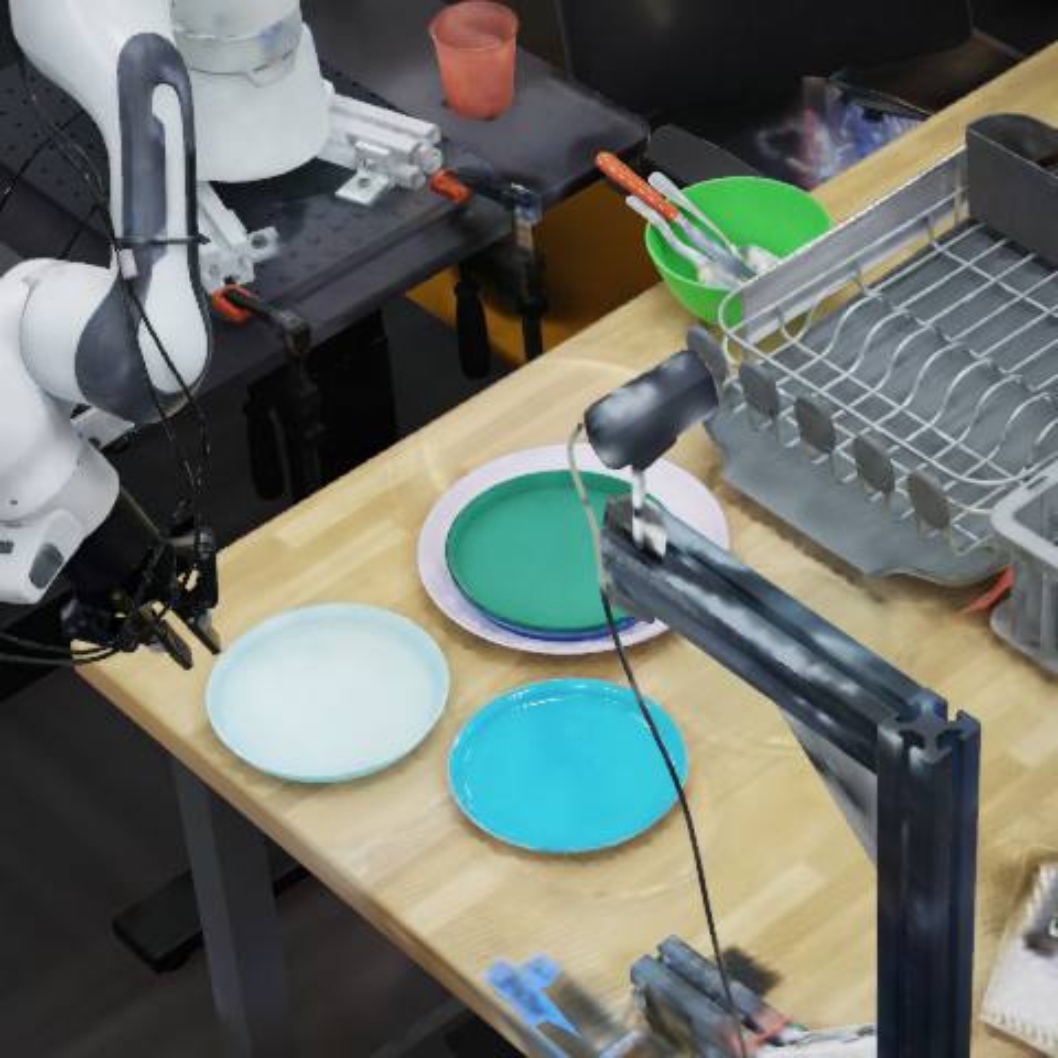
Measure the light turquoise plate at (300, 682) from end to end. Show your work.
True size: about 18.4 cm
Edge pixels: (207, 693), (447, 693)
Apparent size = 447 - 207 = 240 px
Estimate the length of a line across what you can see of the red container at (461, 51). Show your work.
True size: about 6.6 cm
Edge pixels: (439, 58), (513, 58)
Apparent size = 513 - 439 = 74 px
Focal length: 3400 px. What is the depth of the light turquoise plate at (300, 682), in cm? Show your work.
Depth = focal length * true size / apparent size = 3400 * 18.4 / 240 = 260.7 cm
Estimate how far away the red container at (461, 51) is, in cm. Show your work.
Depth = focal length * true size / apparent size = 3400 * 6.6 / 74 = 303.2 cm
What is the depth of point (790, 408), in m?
2.721
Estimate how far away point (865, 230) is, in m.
2.817
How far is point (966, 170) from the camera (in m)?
2.871
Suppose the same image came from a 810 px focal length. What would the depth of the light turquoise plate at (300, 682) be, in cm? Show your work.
Depth = focal length * true size / apparent size = 810 * 18.4 / 240 = 62.1 cm
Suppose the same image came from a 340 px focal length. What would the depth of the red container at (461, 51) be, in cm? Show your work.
Depth = focal length * true size / apparent size = 340 * 6.6 / 74 = 30.3 cm
